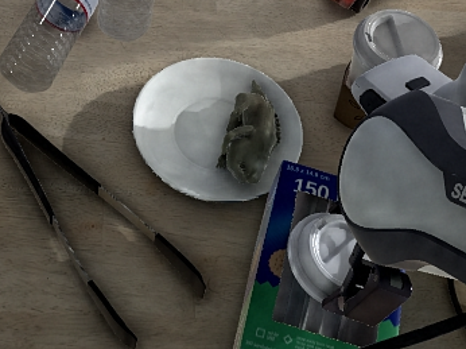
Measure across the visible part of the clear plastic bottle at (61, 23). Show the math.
Real size ≈ 6.2 cm
Endpoints: (31, 6), (80, 34)
Apparent size = √((80 - 31)² + (34 - 6)²) = 56 px
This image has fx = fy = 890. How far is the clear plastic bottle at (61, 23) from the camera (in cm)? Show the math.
Depth = focal length × real size / apparent size = 890 × 6.2 / 56 = 98.5 cm
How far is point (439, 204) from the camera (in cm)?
43.6
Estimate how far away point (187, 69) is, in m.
0.987
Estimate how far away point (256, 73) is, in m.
0.989
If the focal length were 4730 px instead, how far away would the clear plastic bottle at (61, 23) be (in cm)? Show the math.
Depth = focal length × real size / apparent size = 4730 × 6.2 / 56 = 523.7 cm
